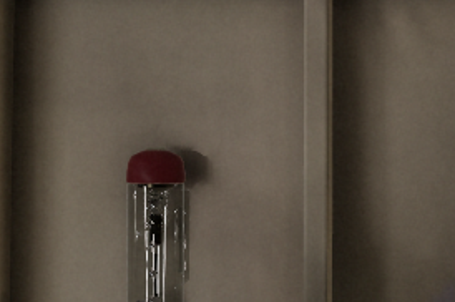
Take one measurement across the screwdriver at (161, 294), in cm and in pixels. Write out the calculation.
Physical size ≈ 1.4 cm
Opposite edges: (126, 294), (184, 295)
Apparent size = √((184 - 126)² + (295 - 294)²) = 58 px
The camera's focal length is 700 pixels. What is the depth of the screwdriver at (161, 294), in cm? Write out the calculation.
Depth = focal length · physical size / apparent size = 700 · 1.4 / 58 = 16.9 cm
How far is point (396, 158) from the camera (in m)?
0.19
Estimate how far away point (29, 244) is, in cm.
18.7
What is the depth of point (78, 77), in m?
0.19
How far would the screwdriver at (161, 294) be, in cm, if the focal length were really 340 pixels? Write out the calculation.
Depth = focal length · physical size / apparent size = 340 · 1.4 / 58 = 8.2 cm
